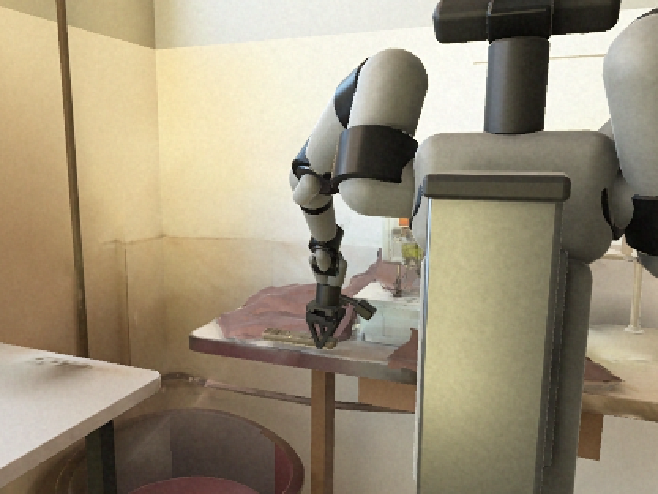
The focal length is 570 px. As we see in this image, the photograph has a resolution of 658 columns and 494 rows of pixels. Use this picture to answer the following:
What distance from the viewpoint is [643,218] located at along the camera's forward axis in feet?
1.795

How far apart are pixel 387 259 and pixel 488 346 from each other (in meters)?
0.878

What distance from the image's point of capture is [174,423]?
75.08 inches

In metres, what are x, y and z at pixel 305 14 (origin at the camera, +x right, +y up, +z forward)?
(-0.075, 0.713, 1.750)

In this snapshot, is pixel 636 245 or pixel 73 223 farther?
pixel 73 223

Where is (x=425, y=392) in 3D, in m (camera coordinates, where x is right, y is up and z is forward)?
(0.082, -0.125, 0.492)

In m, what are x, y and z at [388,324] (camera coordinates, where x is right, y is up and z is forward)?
(0.139, -0.182, 1.337)

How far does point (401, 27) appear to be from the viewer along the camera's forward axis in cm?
166.1

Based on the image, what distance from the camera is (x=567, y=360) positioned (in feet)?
1.896

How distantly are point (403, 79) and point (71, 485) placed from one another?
4.726ft

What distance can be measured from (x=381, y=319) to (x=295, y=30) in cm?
97.1

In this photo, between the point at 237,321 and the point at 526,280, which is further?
the point at 237,321

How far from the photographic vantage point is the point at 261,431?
1792mm

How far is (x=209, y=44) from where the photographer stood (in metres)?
1.874

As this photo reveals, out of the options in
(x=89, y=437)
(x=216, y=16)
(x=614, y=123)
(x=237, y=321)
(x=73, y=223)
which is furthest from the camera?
(x=216, y=16)

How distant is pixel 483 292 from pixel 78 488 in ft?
5.045

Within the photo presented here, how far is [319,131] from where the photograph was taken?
2.618 ft

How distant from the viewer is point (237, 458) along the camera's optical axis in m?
1.883

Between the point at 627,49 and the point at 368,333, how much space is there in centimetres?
95.5

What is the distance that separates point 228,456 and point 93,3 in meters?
1.502

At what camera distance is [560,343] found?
577 mm

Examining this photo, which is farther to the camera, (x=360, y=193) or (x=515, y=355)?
(x=360, y=193)

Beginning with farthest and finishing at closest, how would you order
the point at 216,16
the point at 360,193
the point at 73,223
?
the point at 216,16 → the point at 73,223 → the point at 360,193
